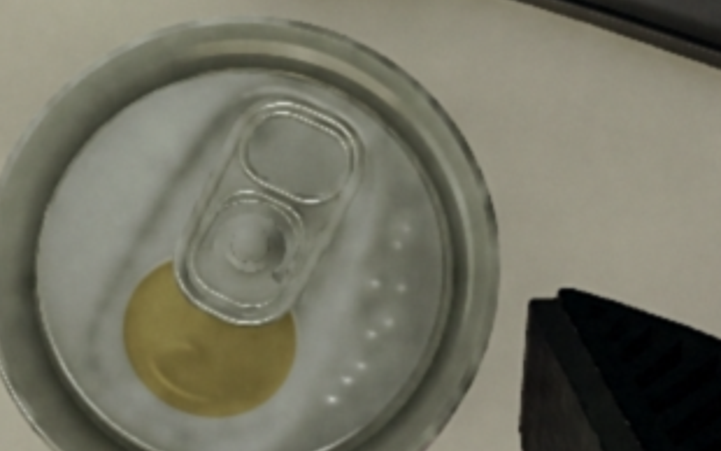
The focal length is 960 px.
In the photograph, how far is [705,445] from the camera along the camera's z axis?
97 mm

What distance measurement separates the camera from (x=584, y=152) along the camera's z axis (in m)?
0.27

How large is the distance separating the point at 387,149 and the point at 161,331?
3.2 cm

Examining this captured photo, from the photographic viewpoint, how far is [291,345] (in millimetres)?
103

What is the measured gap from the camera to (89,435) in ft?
0.32

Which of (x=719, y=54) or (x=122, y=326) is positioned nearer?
(x=122, y=326)

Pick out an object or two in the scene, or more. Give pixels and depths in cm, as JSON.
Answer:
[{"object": "beverage can", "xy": [243, 235], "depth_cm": 10.3}]

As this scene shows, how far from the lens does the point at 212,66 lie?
11.1 cm

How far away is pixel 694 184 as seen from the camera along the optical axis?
0.27m

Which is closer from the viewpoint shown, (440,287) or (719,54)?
(440,287)

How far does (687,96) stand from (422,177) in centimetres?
19.2

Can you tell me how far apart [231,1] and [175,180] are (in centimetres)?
18.1

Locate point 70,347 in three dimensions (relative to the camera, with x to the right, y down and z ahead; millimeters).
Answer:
(-30, 13, 100)

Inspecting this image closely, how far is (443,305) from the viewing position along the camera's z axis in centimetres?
10.4

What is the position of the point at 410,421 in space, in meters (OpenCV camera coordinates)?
(0.005, 0.020, 0.100)

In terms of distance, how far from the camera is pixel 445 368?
0.334 feet

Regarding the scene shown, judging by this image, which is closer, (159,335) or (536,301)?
(159,335)

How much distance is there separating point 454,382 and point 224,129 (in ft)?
0.12
